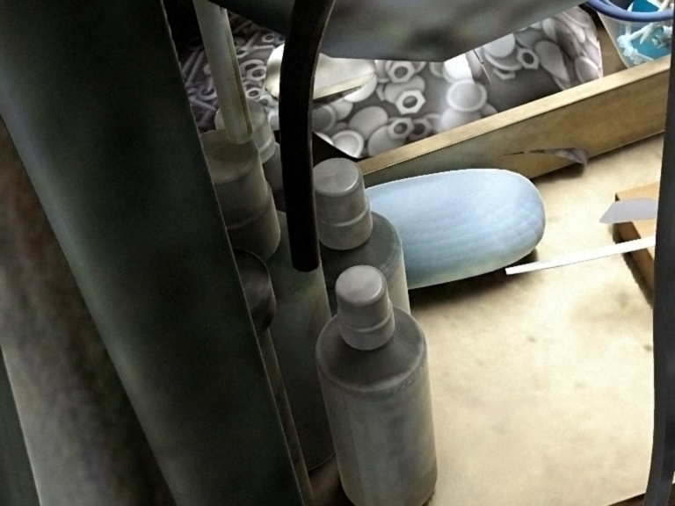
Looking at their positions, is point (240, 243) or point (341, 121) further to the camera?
point (341, 121)

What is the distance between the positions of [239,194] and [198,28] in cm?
28.4

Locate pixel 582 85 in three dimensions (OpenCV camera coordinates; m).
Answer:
(0.101, -0.069, 0.492)

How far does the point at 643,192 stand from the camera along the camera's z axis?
48.0cm

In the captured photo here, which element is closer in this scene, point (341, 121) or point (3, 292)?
point (3, 292)

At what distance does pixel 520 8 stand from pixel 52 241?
0.20 metres

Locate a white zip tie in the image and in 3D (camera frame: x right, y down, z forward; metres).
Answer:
[540, 265], at (0.079, 0.005, 0.463)

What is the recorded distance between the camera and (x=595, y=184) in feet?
1.67

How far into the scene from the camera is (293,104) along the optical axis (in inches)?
9.16

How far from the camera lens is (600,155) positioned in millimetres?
521

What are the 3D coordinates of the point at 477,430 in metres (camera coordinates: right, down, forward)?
(0.052, 0.065, 0.439)

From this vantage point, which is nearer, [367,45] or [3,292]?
[367,45]

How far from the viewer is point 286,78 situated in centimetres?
22.8

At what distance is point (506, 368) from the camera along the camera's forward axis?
455 millimetres

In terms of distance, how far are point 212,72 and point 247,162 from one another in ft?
0.20

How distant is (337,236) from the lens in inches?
15.58

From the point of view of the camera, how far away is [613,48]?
560mm

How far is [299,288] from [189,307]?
0.12 m
